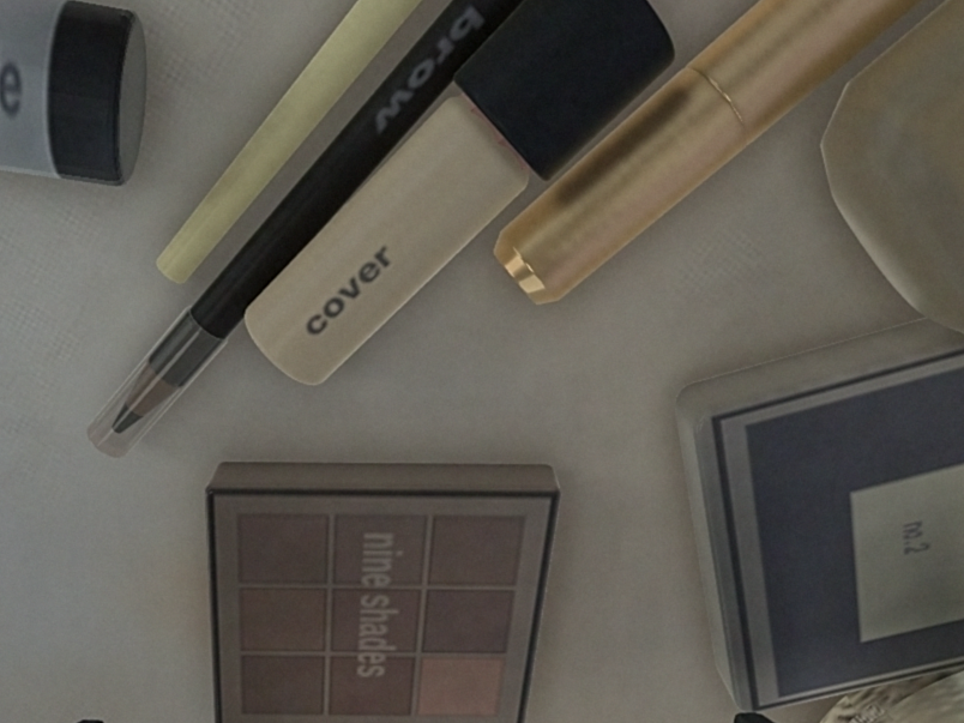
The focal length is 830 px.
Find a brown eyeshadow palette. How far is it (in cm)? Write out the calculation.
Location: (389, 559)
Opposite edges: (208, 596), (544, 599)
Size in pixels = √((544 - 208)² + (599 - 596)²) = 336 px
Physical size ≈ 6.3 cm
Depth = focal length × physical size / size in pixels = 830 × 6.3 / 336 = 15.6 cm
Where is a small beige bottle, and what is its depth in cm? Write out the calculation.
Location: (455, 185)
Opposite edges: (345, 205), (424, 283)
Size in pixels = √((424 - 345)² + (283 - 205)²) = 111 px
Physical size ≈ 1.7 cm
Depth = focal length × physical size / size in pixels = 830 × 1.7 / 111 = 12.7 cm
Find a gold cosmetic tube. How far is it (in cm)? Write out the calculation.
Location: (621, 196)
Opposite edges: (588, 152), (649, 225)
Size in pixels = √((649 - 588)² + (225 - 152)²) = 95 px
Physical size ≈ 1.4 cm
Depth = focal length × physical size / size in pixels = 830 × 1.4 / 95 = 12.2 cm
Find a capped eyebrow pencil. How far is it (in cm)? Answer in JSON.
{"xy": [163, 368], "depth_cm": 13.9}
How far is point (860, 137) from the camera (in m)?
0.11
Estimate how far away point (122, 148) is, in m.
0.12
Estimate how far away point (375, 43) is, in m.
0.12
